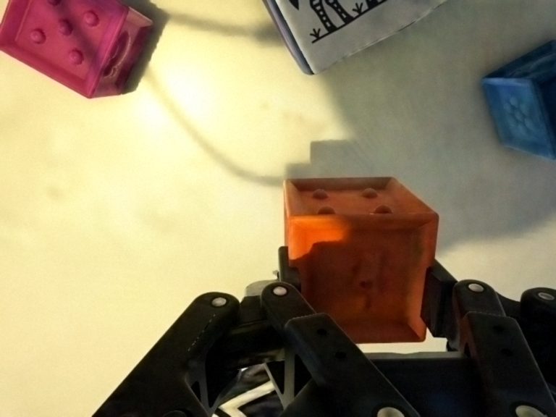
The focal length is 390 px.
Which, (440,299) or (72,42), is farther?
(72,42)

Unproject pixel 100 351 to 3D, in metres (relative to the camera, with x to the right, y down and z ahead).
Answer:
(-0.151, 0.122, 0.334)

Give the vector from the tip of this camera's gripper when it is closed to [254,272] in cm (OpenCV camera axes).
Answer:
(-4.9, 2.7, 14.6)

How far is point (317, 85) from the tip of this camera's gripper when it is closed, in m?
0.15

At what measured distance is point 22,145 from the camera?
0.28m

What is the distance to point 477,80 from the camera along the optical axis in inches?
10.99

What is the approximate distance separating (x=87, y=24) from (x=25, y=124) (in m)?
0.10

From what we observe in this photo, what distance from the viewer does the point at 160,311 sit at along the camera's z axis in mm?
325

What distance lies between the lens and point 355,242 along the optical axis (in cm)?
14.5

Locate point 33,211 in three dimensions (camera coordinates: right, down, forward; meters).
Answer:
(-0.182, 0.002, 0.292)

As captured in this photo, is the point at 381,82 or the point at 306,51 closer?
the point at 306,51

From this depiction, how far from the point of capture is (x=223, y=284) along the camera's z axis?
0.32 metres

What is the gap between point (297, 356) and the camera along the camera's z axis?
9.7 centimetres

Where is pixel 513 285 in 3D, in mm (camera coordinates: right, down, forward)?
(201, 66, 335)

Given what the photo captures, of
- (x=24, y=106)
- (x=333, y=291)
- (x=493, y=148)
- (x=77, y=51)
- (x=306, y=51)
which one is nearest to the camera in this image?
(x=333, y=291)

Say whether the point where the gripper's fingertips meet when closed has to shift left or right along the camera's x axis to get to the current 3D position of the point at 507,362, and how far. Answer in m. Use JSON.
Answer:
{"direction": "right", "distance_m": 0.019}

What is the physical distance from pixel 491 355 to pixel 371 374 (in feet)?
0.09

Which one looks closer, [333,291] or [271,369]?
[271,369]

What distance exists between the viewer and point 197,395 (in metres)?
0.10

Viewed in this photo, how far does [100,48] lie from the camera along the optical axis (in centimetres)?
21.3

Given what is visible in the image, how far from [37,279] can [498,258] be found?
37.4 centimetres

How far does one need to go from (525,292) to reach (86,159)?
27.5 cm

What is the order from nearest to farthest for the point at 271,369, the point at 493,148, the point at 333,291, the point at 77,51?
the point at 271,369
the point at 333,291
the point at 77,51
the point at 493,148

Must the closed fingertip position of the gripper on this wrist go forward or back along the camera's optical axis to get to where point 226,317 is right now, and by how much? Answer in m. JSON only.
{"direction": "back", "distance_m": 0.062}

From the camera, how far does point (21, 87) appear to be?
265 millimetres

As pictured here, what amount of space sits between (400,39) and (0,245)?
1.082ft

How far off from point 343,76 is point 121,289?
23.7 centimetres
